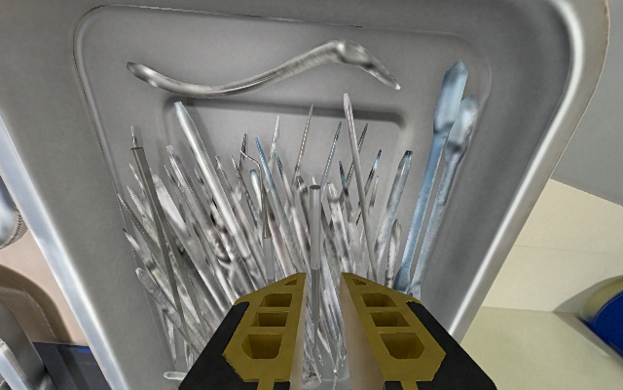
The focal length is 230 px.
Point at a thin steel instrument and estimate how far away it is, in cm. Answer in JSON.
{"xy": [206, 248], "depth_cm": 12.6}
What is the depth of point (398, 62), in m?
0.098
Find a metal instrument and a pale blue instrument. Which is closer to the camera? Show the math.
Metal instrument: at (390, 256), depth ~ 13.6 cm
Pale blue instrument: at (458, 147), depth ~ 10.6 cm
Compare the depths: 10.6 < 13.6
Closer: pale blue instrument
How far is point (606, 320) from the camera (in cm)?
115.5
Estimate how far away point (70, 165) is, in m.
0.102
